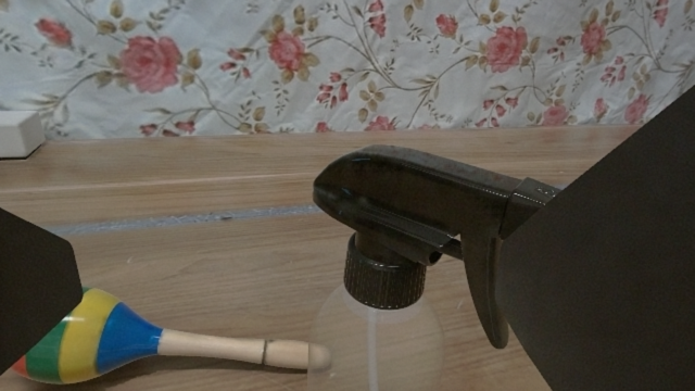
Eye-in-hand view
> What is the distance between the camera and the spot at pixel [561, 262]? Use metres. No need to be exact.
0.05 m.
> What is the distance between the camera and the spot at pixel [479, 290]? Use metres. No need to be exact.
0.14 m.
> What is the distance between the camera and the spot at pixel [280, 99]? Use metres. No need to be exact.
0.70 m.
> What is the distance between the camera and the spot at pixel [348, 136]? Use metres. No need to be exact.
0.72 m.
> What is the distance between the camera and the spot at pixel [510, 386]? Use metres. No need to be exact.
0.28 m.
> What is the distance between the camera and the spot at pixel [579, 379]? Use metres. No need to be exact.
0.05 m.
